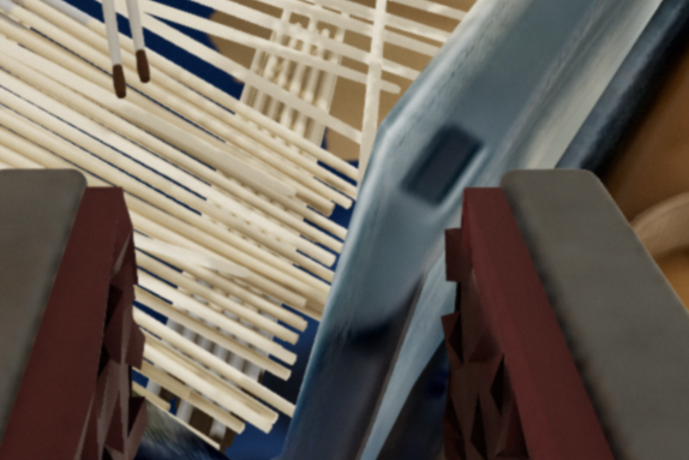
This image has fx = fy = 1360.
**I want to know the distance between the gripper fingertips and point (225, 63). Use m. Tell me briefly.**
Straight-line range from the fingertips to point (225, 63): 0.392 metres.

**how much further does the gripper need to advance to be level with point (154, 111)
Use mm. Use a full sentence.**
For the fingertips to be even with point (154, 111), the arm must advance 346 millimetres.

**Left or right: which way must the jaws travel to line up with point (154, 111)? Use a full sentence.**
Relative to the gripper, point (154, 111) is on the left.

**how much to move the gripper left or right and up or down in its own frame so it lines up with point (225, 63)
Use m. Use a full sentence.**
In the end effector's frame, pointing the fingers straight at point (225, 63) calls for a shift of 0.017 metres left and 0.105 metres down.

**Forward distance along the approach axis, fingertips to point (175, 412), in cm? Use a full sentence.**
Counting only the direction the gripper points, point (175, 412) is ahead of the jaw tips by 27.0 centimetres.

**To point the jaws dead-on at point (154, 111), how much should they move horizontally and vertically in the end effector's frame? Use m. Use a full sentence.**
The sideways and vertical offset from the gripper's axis to point (154, 111) is 0.039 metres left and 0.111 metres down.

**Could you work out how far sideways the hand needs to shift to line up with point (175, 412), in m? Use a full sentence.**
The lateral offset of point (175, 412) from the gripper fingertips is 0.028 metres left.

